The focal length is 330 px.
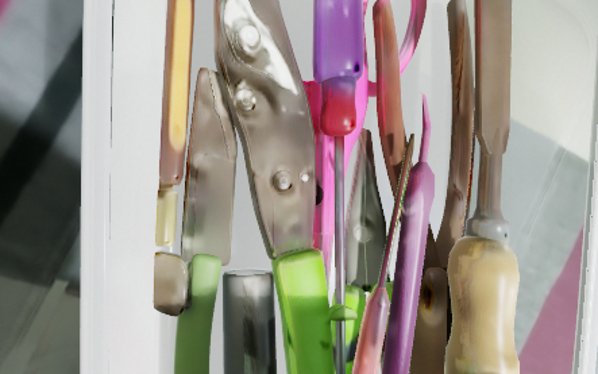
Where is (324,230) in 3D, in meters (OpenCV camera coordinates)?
(0.010, 0.019, 0.142)

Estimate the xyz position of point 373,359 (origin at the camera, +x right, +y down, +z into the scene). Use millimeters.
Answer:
(29, 70, 131)

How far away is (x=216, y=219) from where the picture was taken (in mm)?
123

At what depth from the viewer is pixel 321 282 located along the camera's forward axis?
0.12 m

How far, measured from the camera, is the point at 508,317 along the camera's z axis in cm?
12.5

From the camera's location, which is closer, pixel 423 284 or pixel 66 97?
pixel 66 97

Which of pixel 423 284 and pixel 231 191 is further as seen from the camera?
pixel 423 284

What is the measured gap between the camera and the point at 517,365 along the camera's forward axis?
0.12 metres

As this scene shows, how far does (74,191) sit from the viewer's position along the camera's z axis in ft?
0.40

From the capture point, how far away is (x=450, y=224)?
0.508 feet

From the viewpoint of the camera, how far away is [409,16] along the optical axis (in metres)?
0.16

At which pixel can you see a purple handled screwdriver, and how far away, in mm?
(338, 0), 128 mm

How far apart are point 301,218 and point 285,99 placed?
1.80 inches

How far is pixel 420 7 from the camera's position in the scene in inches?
6.32

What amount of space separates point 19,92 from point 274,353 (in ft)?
0.47

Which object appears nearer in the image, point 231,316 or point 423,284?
point 231,316

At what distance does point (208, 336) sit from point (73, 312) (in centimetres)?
5.8

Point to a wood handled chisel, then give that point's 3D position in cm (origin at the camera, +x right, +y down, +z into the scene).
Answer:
(489,249), at (6.7, 2.3, 12.7)

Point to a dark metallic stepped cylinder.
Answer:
(239, 371)

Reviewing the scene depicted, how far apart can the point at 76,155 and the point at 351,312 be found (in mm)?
127
